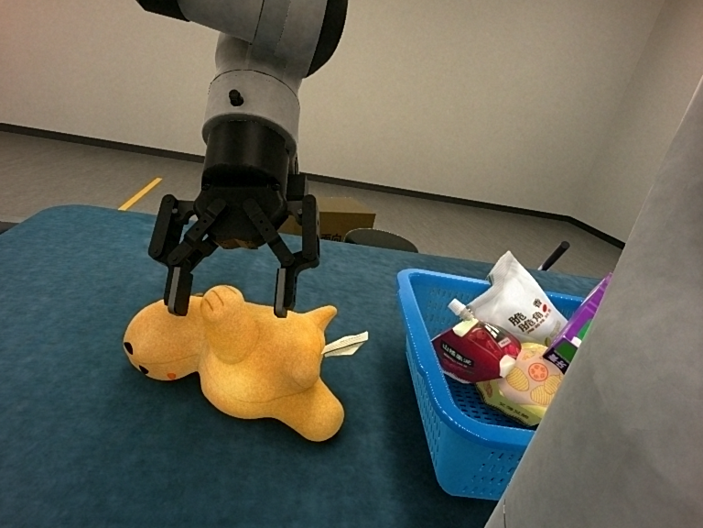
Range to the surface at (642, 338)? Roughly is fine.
Approximately 4 inches.
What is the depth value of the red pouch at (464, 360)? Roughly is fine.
Approximately 17 inches.
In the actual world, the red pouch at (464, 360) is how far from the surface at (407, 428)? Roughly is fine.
Approximately 4 inches.
